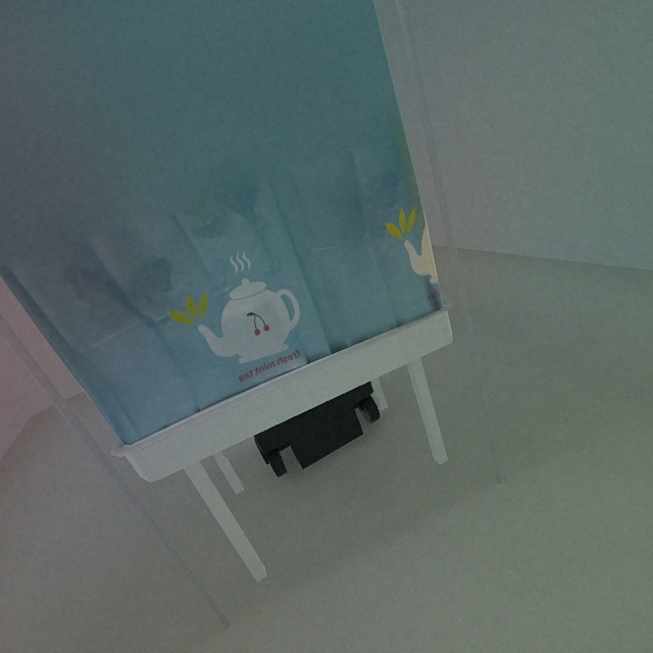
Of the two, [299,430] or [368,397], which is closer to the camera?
[299,430]

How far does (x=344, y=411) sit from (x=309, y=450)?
9.25 inches

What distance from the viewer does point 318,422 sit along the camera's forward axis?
1706mm

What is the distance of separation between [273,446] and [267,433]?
2.54 inches

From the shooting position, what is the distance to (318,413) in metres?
1.693

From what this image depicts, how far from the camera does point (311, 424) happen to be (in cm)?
169.4

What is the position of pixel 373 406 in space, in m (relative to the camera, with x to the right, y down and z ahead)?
(0.227, 0.384, 1.824)

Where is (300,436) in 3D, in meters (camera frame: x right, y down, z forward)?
(-0.116, 0.488, 1.692)

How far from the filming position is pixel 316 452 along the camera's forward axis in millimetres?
1748

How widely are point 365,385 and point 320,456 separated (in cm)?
39.2

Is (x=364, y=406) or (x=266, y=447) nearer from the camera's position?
(x=266, y=447)

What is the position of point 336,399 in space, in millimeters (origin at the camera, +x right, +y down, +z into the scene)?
(44, 327, 1708)

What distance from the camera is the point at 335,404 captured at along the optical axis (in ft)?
5.617

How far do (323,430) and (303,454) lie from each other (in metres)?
0.143

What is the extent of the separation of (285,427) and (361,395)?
376mm

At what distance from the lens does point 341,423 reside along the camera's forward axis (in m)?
1.757

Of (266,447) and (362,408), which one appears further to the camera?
(362,408)

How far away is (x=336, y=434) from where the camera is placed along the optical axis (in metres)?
1.761

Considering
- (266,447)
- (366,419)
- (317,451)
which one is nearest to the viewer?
(266,447)

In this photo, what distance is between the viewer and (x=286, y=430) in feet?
5.421

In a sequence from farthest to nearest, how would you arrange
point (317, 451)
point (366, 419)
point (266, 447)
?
point (366, 419) > point (317, 451) > point (266, 447)

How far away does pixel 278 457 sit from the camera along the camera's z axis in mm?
1707

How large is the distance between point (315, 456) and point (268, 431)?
0.265 metres
